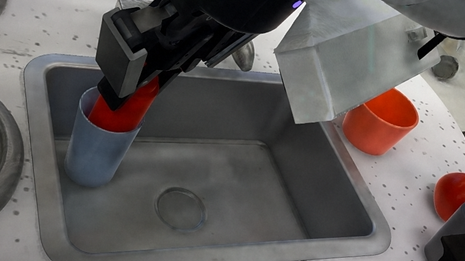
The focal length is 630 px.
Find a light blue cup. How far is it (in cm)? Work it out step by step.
Location: (100, 161)
Edges: (73, 127), (124, 156)
Span in the image = √((124 - 73)² + (156 - 127)²) = 59 px
True span ≈ 4.3 cm
Depth = focal length × true span / span in the image = 630 × 4.3 / 59 = 45.9 cm
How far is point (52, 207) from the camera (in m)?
0.366
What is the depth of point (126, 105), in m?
0.426
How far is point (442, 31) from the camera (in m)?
0.219
